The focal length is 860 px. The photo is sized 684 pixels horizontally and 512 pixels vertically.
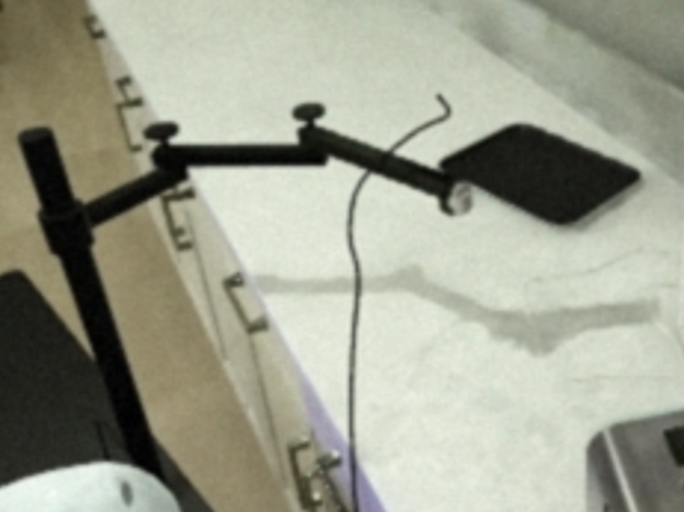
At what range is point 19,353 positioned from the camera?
1.578 metres

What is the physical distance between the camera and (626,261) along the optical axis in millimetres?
1189

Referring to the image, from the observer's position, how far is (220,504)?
2235mm

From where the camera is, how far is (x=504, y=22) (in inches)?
68.52

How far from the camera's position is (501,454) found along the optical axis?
38.00 inches

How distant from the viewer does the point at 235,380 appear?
7.532 feet

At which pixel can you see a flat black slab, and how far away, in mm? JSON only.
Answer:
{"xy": [540, 176], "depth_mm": 1403}
